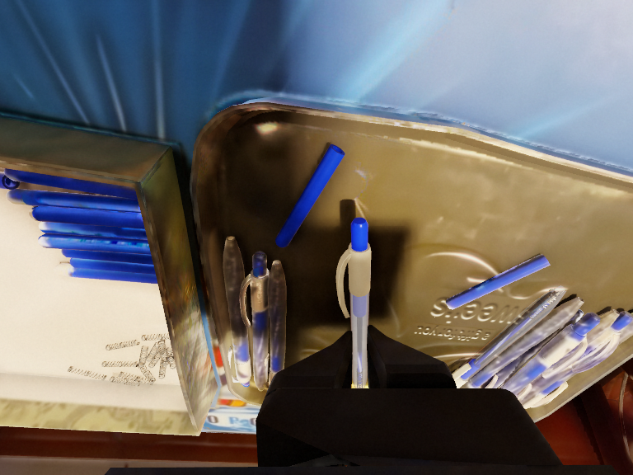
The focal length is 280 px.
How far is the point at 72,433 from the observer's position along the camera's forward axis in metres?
0.644

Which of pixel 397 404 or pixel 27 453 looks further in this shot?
pixel 27 453

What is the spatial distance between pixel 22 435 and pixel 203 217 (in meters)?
0.820

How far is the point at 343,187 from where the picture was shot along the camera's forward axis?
126 millimetres

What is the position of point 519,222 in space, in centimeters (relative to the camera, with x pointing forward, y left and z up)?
(12.4, -9.9, 0.8)

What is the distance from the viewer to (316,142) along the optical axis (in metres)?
0.116

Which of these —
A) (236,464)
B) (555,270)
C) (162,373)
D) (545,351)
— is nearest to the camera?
(555,270)

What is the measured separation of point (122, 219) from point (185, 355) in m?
0.080

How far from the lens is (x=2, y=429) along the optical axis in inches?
25.58

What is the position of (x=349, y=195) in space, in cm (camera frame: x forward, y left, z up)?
(12.8, -1.6, 2.0)

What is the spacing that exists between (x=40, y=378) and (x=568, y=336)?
36.9cm

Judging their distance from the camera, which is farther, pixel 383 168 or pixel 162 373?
pixel 162 373

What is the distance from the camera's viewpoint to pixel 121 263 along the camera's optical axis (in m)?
0.161

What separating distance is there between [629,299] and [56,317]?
35.1 cm

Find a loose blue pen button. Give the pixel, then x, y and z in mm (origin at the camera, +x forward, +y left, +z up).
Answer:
(304,203), at (125, 4, 15)

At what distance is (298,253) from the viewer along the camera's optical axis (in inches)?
5.95

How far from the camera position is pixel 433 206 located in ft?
0.411

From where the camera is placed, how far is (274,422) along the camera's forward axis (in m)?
0.073
